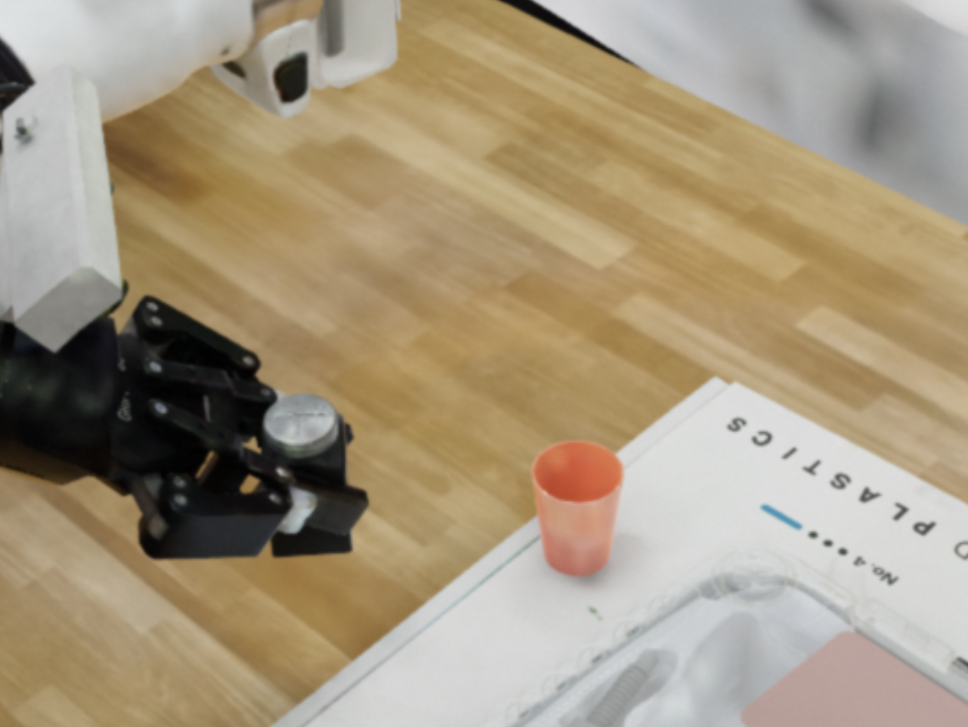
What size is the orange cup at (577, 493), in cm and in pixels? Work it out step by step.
Physical size ≈ 6.1 cm
Endpoints: (577, 440), (577, 576)
Size in the image = 576 - 440 = 136 px
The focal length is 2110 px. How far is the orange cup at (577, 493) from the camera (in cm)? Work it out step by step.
Depth = focal length * physical size / size in the image = 2110 * 6.1 / 136 = 94.6 cm
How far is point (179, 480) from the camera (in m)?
0.823
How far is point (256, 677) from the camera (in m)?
1.074
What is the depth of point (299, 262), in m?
1.333
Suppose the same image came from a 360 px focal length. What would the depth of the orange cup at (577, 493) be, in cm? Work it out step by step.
Depth = focal length * physical size / size in the image = 360 * 6.1 / 136 = 16.1 cm
